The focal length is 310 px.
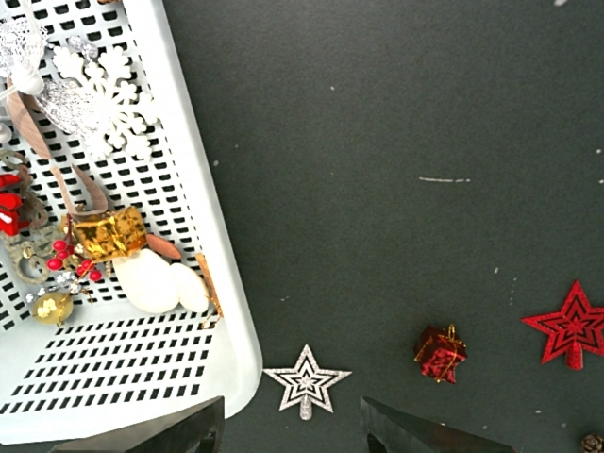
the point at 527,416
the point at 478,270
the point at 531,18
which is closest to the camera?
the point at 531,18

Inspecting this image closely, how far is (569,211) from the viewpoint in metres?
0.26

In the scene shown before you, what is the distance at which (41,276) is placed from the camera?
0.29 meters

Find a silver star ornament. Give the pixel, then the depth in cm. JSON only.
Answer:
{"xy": [304, 402], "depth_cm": 33.9}

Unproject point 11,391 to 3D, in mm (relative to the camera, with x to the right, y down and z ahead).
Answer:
(-237, 134, 256)

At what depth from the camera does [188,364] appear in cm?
24.7

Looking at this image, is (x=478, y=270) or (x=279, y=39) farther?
(x=478, y=270)

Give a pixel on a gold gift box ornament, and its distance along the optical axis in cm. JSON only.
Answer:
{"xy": [104, 239], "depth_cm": 24.2}

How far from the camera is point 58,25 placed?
0.22 metres

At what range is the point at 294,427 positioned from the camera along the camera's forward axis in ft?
1.21

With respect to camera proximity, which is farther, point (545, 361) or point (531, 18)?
point (545, 361)

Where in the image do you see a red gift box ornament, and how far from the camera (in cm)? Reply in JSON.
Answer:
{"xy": [444, 354], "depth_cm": 27.6}

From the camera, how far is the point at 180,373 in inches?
9.53

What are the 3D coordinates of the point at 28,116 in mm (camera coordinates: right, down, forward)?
(-192, -77, 221)

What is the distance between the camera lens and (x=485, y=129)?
0.786 ft

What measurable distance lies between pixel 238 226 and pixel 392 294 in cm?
15.7

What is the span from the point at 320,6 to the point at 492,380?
1.261ft

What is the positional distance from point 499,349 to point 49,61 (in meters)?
0.46

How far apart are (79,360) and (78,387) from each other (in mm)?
28

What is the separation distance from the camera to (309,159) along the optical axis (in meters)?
0.25

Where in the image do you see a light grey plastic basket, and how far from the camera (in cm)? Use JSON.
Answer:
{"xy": [220, 377], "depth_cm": 23.1}

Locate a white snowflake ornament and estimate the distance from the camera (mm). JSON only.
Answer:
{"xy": [144, 109], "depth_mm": 229}
